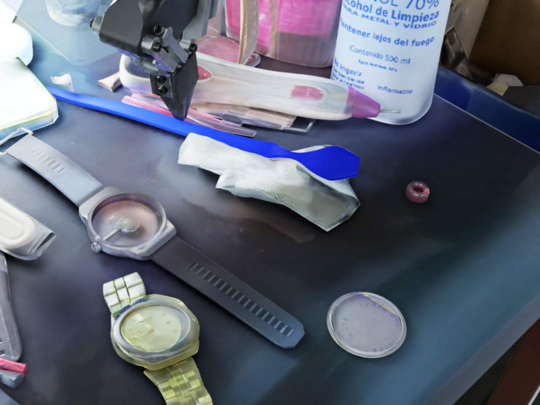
The gold watch located at 134,335 is at a depth of 41.8 cm.
Comparing the white strap watch located at 33,240 and pixel 99,112, the smaller distance from the camera belongs to the white strap watch located at 33,240.
Between pixel 509,378 and the dark grey watch located at 109,209, the one lying at greater depth is pixel 509,378.
The crumpled white tissue located at 286,181 lies at roughly 50.5 cm from the camera.
